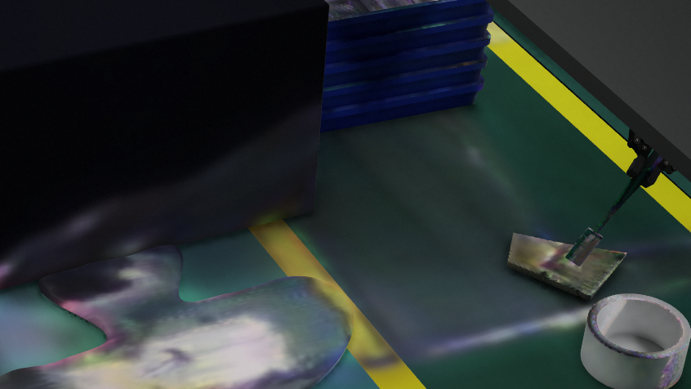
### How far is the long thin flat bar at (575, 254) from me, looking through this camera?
~204 cm

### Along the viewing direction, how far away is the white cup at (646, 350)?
~199 cm

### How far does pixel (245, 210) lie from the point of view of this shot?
~208 cm

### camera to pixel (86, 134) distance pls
~193 cm

